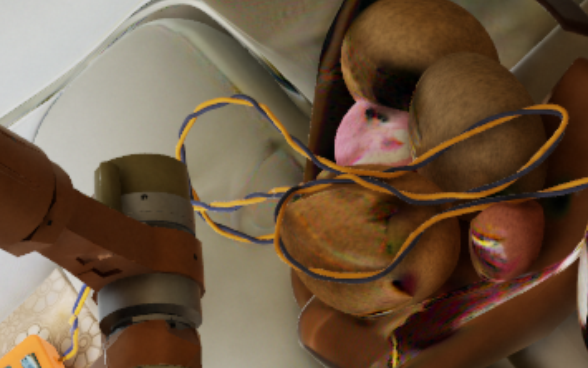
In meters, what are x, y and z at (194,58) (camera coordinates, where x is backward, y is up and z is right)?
(-2.867, 0.093, -0.074)

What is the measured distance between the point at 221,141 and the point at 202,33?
136mm

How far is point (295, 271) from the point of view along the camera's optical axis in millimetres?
2600

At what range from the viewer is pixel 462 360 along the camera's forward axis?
2.571 meters

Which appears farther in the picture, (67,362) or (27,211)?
(67,362)

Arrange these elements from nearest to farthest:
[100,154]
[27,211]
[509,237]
1. [27,211]
2. [509,237]
3. [100,154]

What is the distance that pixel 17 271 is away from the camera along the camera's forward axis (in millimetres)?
3042

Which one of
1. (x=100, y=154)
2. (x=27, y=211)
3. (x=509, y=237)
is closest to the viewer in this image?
(x=27, y=211)

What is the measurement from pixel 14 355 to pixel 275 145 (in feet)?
1.052

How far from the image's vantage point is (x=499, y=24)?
2.757 metres

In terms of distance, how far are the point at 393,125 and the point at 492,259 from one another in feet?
0.478

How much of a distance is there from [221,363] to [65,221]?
0.461 metres

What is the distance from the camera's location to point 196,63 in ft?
9.390

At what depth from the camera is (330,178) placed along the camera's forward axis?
8.541 ft

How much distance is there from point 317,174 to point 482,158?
19.0cm

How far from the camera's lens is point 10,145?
221.0 cm

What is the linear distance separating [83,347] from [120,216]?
65.1cm

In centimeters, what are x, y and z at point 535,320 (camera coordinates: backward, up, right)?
(-258.0, -9.2, 16.2)

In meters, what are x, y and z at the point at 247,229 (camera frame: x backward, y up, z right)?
(-2.736, -0.032, -0.033)

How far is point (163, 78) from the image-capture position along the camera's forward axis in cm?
286.3

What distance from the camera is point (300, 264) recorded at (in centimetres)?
255.6

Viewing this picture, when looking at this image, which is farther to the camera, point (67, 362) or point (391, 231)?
point (67, 362)
